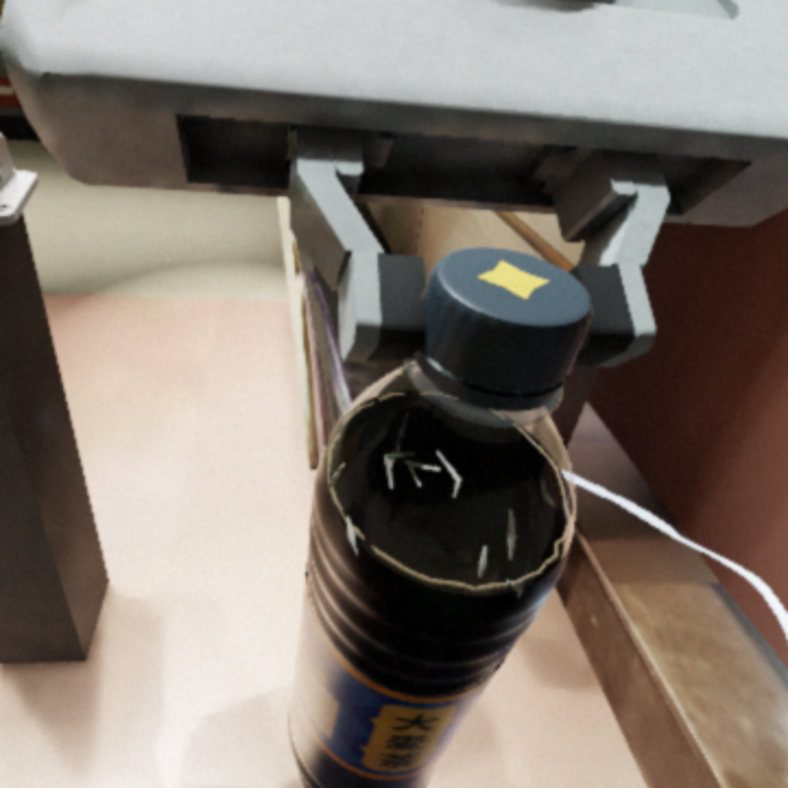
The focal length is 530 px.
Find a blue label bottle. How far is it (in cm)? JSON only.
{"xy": [407, 527], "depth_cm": 10.6}
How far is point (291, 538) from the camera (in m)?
1.10
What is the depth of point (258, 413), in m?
1.42
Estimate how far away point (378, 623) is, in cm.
12.0
